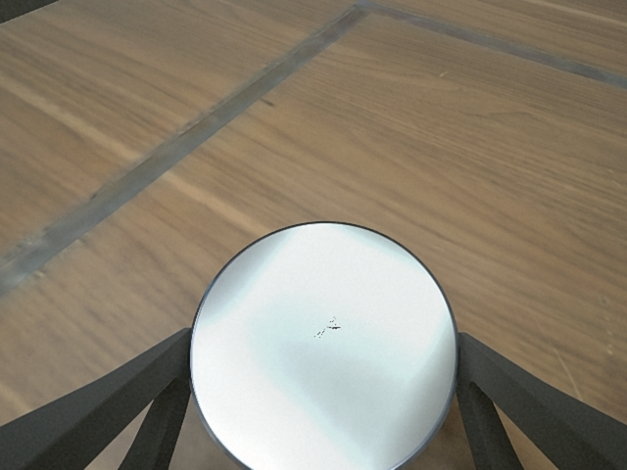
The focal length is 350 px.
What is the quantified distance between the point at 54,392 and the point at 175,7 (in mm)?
306

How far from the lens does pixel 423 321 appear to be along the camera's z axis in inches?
4.28

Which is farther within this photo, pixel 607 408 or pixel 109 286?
pixel 109 286

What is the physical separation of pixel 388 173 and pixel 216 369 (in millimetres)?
138

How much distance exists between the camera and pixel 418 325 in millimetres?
108

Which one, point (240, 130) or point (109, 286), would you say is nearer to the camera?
point (109, 286)

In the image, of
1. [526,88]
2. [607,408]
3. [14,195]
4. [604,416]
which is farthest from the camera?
[526,88]

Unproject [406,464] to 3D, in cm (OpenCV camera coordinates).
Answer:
(2.4, 5.8, 8.8)

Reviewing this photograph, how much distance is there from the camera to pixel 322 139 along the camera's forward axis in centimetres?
21.1

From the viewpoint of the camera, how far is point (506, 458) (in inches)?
3.44

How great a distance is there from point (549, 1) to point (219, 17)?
0.30 metres

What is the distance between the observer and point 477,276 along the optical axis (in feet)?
0.52

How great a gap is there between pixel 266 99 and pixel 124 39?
0.443ft

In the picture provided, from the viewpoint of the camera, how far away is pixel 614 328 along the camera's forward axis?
0.14 meters

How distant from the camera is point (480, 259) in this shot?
0.16 m

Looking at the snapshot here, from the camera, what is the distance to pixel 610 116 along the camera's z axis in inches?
8.76

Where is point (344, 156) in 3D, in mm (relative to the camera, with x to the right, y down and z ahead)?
(18, -46, 203)
